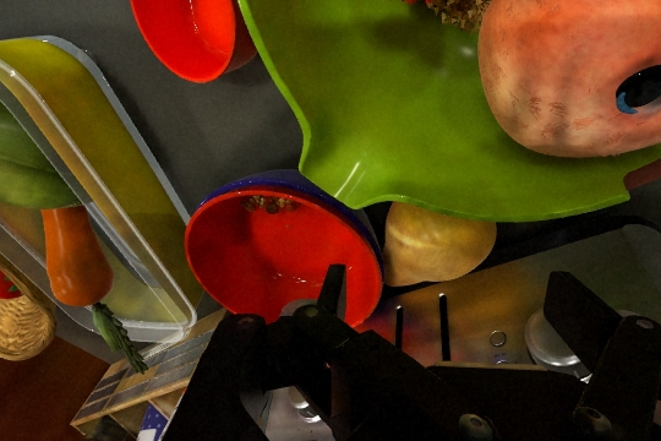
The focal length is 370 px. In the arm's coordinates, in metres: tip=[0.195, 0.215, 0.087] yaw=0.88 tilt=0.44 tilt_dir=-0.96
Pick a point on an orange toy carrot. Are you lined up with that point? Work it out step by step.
Orange toy carrot: at (72, 260)
Going straight down, the gripper lands at: (439, 205)
Offset right in the image ≈ -0.265 m
Offset up in the image ≈ -0.078 m
Image right, in the arm's axes = (cos(yaw), sin(yaw)) = (cos(0.88), sin(0.88)) = (0.637, 0.771)
Image up, in the arm's axes = (-sin(yaw), cos(yaw)) = (-0.771, 0.637)
Move = offset right * image right + offset up * image up = -0.265 * (0.637, 0.771) + (-0.078) * (-0.771, 0.637) = (-0.109, -0.254) m
Target = tip + move = (0.195, 0.215) + (-0.109, -0.254) = (0.086, -0.039) m
Length of the move = sqrt((-0.109)^2 + (-0.254)^2) = 0.276 m
Lined up (within 0.02 m)? 0.276 >= 0.02, so no
